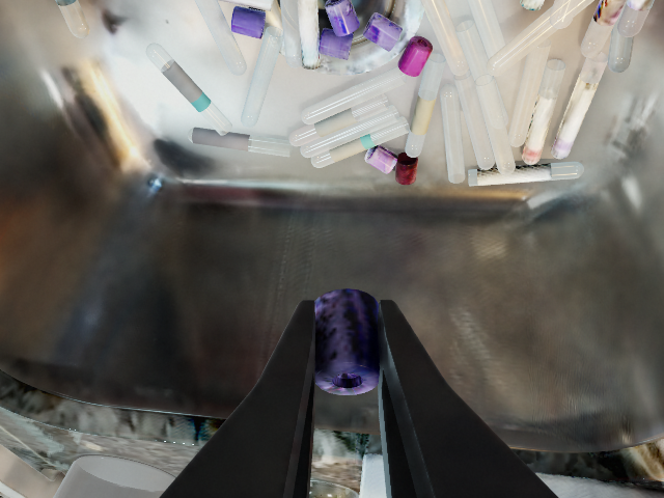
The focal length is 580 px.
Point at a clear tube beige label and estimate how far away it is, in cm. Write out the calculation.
Location: (355, 112)
Opposite edges: (289, 141), (387, 100)
Size in the image = sqrt((387 - 289)**2 + (141 - 100)**2) = 106 px
Physical size ~ 7.6 cm
Distance = focal length * physical size / size in the image = 580 * 7.6 / 106 = 41.6 cm
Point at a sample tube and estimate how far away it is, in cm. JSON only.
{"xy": [545, 92], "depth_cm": 35.2}
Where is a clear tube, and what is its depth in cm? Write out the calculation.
Location: (331, 139)
Opposite edges: (302, 154), (398, 111)
Size in the image = sqrt((398 - 302)**2 + (154 - 111)**2) = 105 px
Physical size ~ 7.6 cm
Distance = focal length * physical size / size in the image = 580 * 7.6 / 105 = 42.0 cm
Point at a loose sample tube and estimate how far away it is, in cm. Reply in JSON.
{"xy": [633, 20], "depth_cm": 29.5}
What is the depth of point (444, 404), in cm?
8.7
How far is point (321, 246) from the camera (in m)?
0.443
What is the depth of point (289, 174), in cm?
45.2
